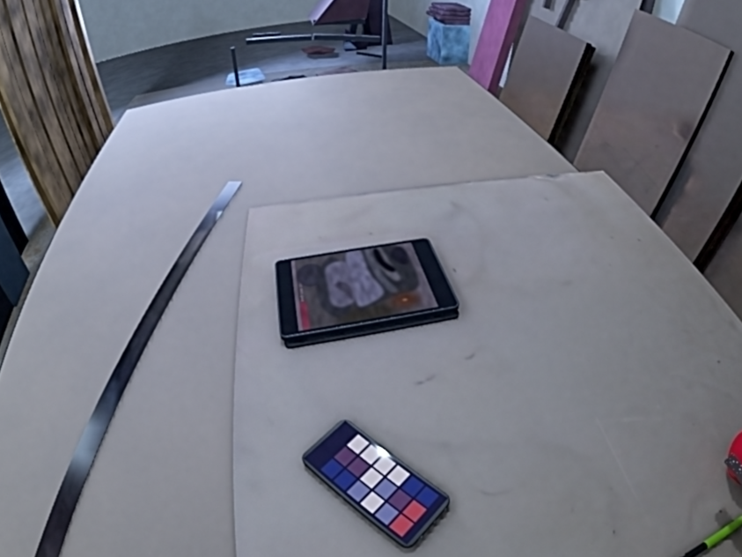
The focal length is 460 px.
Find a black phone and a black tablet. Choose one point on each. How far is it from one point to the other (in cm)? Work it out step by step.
Black phone: pixel (403, 514), depth ~ 43.3 cm
Black tablet: pixel (331, 288), depth ~ 67.3 cm
Difference in the image plane ~ 25.3 cm
Depth difference = 67.3 - 43.3 = 24.0 cm
Total distance = sqrt(difference in the image plane**2 + depth difference**2) = sqrt(25.3**2 + 24.0**2) = 34.9 cm
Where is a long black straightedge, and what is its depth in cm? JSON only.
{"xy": [69, 502], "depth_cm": 39.9}
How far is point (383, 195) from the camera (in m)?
0.89
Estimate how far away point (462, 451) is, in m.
0.50
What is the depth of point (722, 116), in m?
1.30
